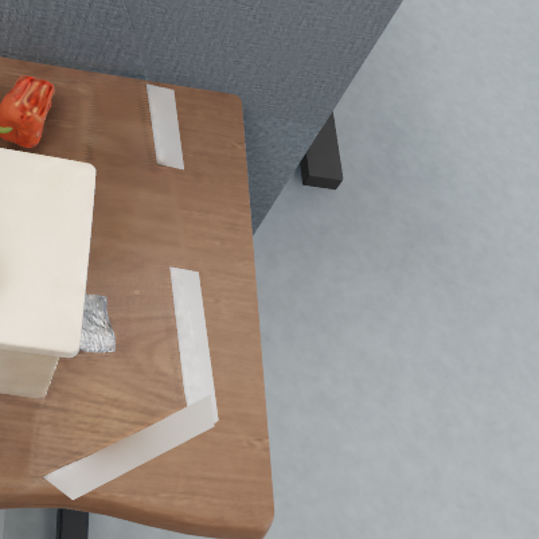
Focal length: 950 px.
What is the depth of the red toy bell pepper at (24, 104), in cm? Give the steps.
Physical span ≈ 6.0 cm
Edge pixels: (13, 142), (33, 78)
Apparent span = √((33 - 13)² + (142 - 78)²) = 67 px
Depth = focal length × physical span / apparent span = 950 × 6.0 / 67 = 85.1 cm
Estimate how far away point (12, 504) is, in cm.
65.1
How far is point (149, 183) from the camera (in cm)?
82.2
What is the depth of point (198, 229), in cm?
80.6
